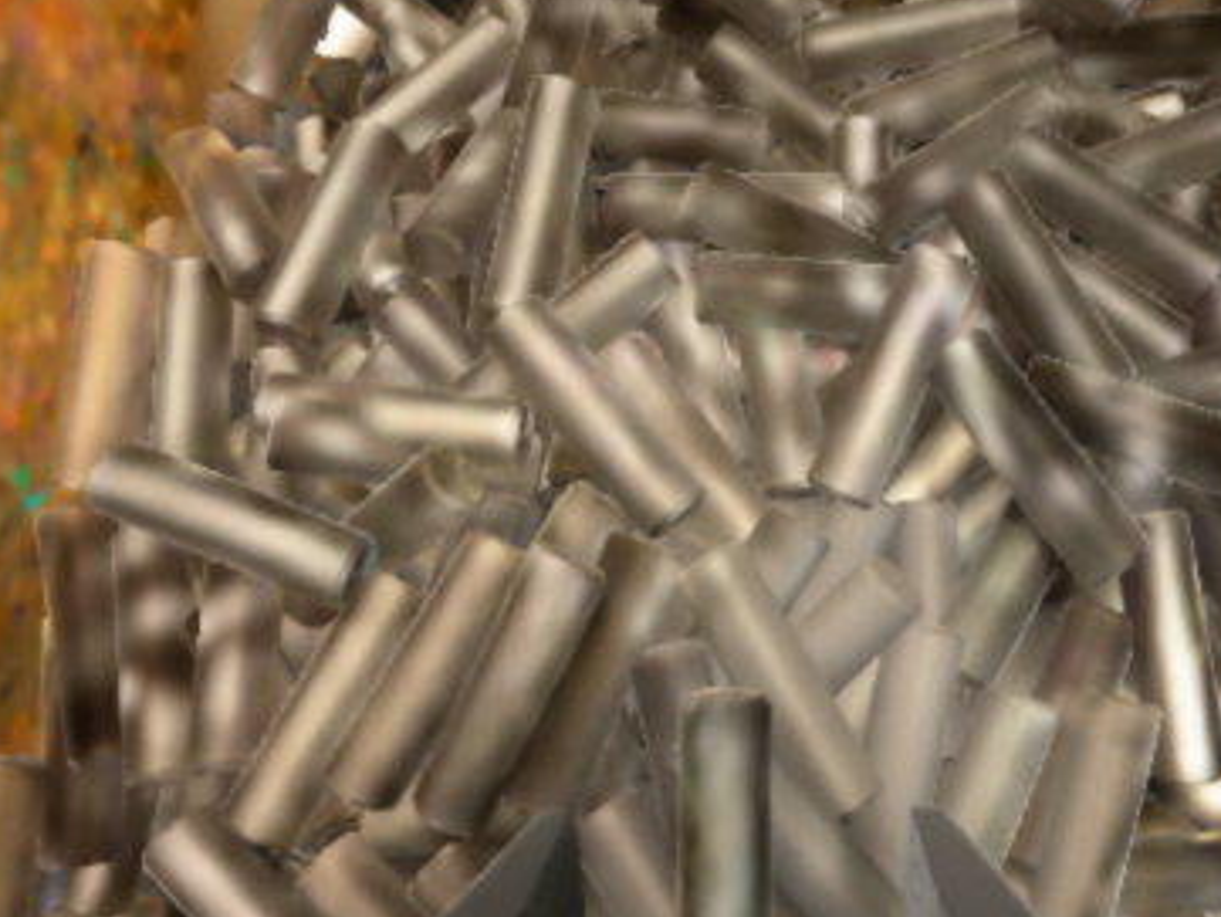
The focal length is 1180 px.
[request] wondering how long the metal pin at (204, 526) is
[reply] 3.4 centimeters
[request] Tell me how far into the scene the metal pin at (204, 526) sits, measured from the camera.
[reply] 13.7 centimeters
